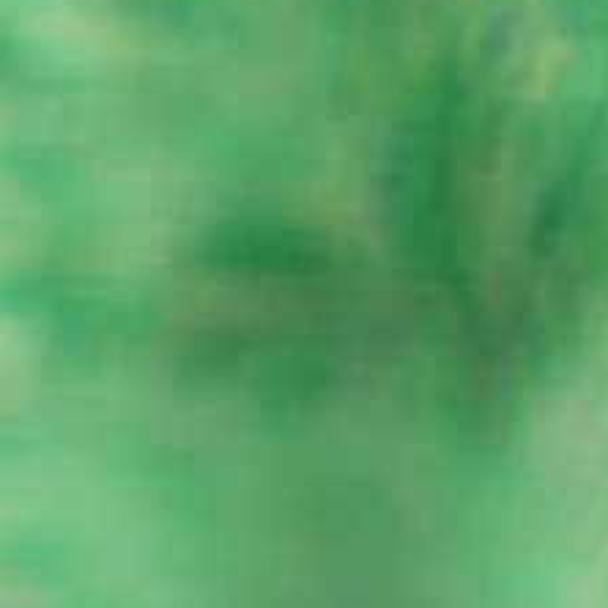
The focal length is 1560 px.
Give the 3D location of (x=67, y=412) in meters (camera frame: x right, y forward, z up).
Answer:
(-0.013, 0.085, -0.006)

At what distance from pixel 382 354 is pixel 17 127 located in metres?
0.023

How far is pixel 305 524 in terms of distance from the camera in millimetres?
88

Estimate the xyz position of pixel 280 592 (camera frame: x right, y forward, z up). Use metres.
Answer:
(-0.001, 0.091, -0.017)

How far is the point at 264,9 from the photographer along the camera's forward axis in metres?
0.077

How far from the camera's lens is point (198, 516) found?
0.288 ft

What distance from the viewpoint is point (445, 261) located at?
8.1 centimetres

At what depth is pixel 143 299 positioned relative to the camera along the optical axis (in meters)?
0.083

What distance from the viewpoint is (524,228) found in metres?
0.081

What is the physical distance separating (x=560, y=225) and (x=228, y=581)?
2.8 cm

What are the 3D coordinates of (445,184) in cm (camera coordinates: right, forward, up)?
(0.7, 8.0, 0.6)

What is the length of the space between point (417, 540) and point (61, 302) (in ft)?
0.080

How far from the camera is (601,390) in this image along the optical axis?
8.6 centimetres

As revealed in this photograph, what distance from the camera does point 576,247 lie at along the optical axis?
82mm

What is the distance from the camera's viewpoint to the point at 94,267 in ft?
0.270
